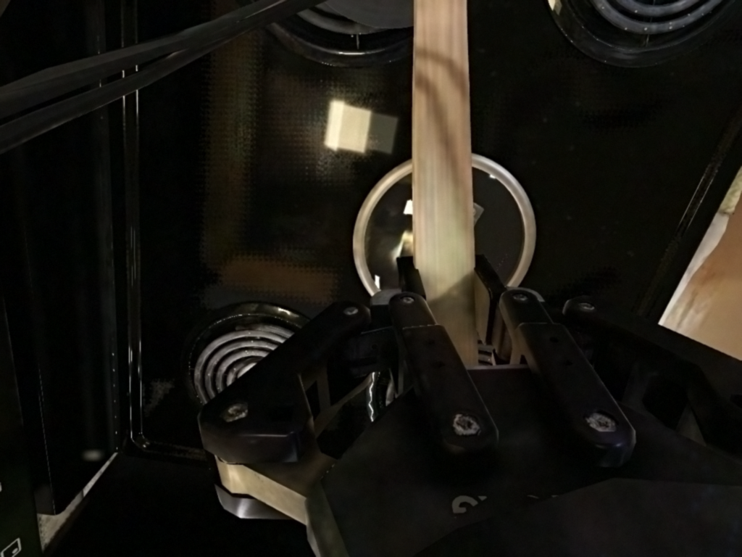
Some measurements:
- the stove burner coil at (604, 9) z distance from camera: 31.3 centimetres
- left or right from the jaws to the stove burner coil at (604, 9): Right
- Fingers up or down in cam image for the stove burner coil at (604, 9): Up
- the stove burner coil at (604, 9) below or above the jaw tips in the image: Above
